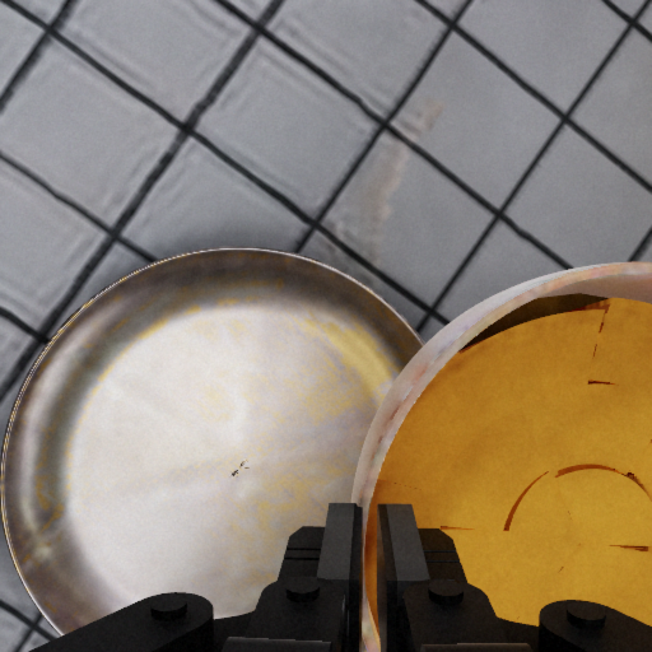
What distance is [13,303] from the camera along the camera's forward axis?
227 millimetres

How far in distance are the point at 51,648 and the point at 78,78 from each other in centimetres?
17.6

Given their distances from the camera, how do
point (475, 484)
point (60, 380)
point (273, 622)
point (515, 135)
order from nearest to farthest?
point (273, 622) < point (475, 484) < point (60, 380) < point (515, 135)

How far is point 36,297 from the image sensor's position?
0.749 feet

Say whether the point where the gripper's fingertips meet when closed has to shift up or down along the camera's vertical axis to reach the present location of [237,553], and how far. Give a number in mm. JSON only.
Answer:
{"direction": "down", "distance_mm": 27}

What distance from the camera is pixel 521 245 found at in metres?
0.251

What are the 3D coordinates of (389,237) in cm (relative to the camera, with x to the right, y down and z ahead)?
(2.0, -2.8, 24.3)

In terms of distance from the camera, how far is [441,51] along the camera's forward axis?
0.788ft

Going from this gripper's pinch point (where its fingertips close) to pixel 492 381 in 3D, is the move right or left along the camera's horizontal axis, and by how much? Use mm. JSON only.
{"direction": "right", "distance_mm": 26}

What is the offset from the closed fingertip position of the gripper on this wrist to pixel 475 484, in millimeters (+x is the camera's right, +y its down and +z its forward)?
(24, -12, 18)

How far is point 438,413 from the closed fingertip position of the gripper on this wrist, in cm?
3.4

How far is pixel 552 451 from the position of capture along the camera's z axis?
16.7cm

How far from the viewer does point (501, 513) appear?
6.57 inches

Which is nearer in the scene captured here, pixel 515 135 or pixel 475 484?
pixel 475 484

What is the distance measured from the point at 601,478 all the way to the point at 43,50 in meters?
0.191

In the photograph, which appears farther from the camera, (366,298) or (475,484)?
(366,298)

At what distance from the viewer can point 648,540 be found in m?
0.175

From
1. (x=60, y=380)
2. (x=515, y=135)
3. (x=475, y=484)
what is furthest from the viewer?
(x=515, y=135)

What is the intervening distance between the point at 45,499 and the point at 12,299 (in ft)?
0.200

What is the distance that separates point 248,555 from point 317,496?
29mm

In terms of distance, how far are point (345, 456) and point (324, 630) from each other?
14.7cm

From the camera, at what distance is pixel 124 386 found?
233 mm

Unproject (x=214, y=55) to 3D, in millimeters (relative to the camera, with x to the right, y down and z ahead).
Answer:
(-34, -82, 230)

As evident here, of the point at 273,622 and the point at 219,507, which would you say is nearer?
the point at 273,622

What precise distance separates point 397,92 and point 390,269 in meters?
0.056

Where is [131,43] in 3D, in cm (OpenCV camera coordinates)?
(-5.8, -8.4, 22.6)

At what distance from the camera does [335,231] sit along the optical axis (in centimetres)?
24.0
